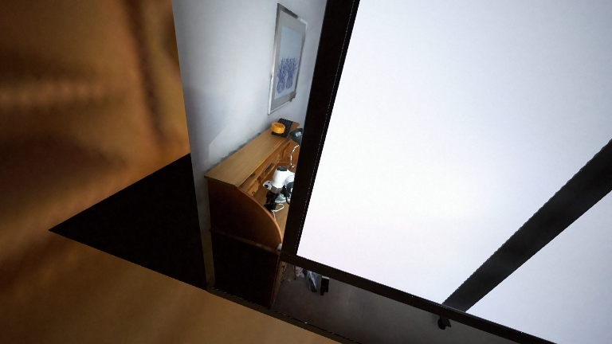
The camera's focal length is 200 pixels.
What's the distance to the spot at pixel <236, 31> from the camera position in centimeters? Roughly is fine. Spell it out.
one hundred ten centimetres
distance from camera to the spot at pixel <403, 313> in centimeters? Roughly is fine. Spell it out.
one hundred eighty-three centimetres
Judging from the image, how far is the spot at pixel <236, 31> from the spot at pixel <228, 145> in centimeters? Roughly is fine. Spell it out.
sixty-five centimetres
What depth would a depth sensor at the camera report for the spot at pixel <317, 315> in centimeters? Roughly is fine. Spell it out.
one hundred sixty-nine centimetres
